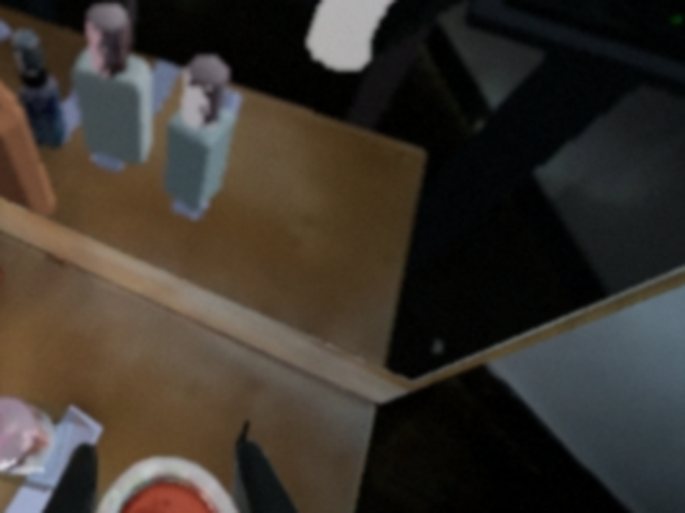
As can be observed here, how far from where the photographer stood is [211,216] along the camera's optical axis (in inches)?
5.91

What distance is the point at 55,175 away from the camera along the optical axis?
0.153 m

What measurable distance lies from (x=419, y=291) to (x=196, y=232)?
68 millimetres

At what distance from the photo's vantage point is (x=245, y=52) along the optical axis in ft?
0.299

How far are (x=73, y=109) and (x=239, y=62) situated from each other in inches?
2.27

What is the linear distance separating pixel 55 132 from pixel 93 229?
0.207 feet

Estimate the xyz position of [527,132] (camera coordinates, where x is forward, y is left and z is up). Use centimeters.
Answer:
(9.9, -2.8, 2.3)

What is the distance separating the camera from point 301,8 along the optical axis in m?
0.081

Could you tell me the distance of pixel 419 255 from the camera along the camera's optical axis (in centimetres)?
14.1

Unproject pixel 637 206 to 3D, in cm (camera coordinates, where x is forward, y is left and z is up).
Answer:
(11.0, -4.6, 1.1)

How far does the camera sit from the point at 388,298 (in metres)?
0.166

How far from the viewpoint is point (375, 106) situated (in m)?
0.099

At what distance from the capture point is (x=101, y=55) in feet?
0.320

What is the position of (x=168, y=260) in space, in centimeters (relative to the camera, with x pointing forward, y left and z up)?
(18.9, 6.9, -0.1)

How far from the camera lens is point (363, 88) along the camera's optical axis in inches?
3.75
